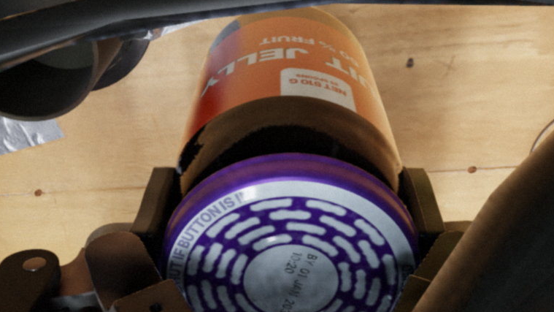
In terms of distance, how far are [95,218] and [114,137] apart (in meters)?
0.07

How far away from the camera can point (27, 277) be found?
0.14 meters

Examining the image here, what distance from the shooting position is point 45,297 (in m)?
0.14

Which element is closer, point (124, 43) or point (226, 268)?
point (226, 268)

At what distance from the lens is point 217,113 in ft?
0.57

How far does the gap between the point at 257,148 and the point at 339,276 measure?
38 millimetres

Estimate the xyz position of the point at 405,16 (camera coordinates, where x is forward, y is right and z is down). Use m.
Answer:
(0.354, 0.073, -0.079)

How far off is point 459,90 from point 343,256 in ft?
0.82

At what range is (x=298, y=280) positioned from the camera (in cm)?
15.7

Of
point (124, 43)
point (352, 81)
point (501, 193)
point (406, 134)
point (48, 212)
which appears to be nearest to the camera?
point (501, 193)

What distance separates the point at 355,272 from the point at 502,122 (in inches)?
10.48

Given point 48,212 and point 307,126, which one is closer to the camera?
point 307,126

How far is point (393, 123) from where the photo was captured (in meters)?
0.39

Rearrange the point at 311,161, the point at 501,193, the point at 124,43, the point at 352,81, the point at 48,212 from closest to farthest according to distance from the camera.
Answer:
the point at 501,193 → the point at 311,161 → the point at 352,81 → the point at 124,43 → the point at 48,212

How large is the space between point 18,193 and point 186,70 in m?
0.15

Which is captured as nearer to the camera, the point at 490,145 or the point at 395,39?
the point at 395,39

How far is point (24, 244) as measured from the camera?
0.44 metres

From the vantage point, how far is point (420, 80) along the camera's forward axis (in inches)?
14.72

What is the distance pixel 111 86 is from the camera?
0.38 metres

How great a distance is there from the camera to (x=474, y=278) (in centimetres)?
2.0

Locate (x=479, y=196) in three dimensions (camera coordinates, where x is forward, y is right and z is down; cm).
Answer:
(41.5, 13.5, 2.7)

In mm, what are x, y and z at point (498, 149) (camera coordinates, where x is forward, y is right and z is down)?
(397, 141, -4)

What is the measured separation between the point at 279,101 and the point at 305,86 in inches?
0.45
